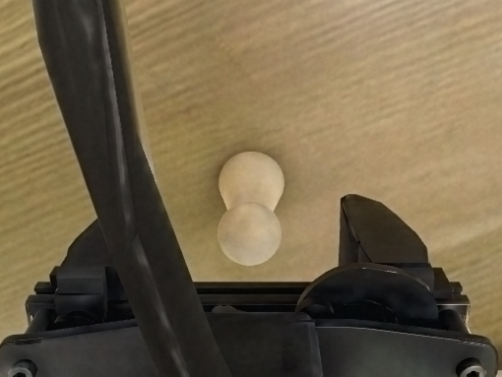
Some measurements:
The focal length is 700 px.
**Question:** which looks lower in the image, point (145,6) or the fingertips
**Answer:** In the image, the fingertips appear lower than point (145,6).

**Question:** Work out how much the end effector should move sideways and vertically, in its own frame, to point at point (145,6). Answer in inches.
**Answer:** Aligning the claw with point (145,6) in the gripper frame takes 1.5 in left and 2.2 in up.

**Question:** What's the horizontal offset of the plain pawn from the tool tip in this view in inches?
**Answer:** Best guess: 0.1 in left.

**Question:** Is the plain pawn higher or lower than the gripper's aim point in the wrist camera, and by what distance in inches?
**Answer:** The plain pawn is 0.2 in down.

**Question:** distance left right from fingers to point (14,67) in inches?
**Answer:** It comes to 3.4 in left.

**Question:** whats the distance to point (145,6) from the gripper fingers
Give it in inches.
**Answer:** 3.8 in.

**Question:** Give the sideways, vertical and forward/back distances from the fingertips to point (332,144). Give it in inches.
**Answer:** The move is 1.2 in right, 0.2 in up and 2.7 in forward.

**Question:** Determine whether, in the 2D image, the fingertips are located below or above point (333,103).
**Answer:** The fingertips appear below point (333,103) in the 2D image.

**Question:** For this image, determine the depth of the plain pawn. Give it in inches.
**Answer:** 8.3 in, roughly.

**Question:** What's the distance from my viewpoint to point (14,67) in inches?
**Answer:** The depth is 10.0 in.

